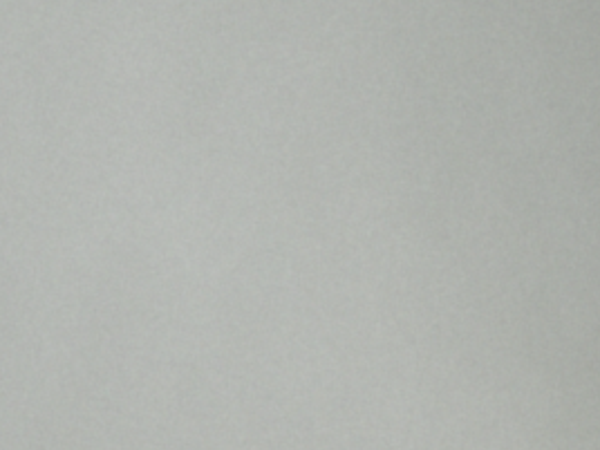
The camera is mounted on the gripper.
Estimate how far from the lens point (x=419, y=10) is. (Unit: mm) Answer: 235
What distance is point (x=213, y=92) from the camera at, in mm? Answer: 241
Report the point-to-point distance between point (x=144, y=213) and point (x=173, y=345). (Unit: mm) Answer: 21
Estimate the true distance between point (x=204, y=323) and point (x=486, y=256). (Unit: mm) Answer: 45
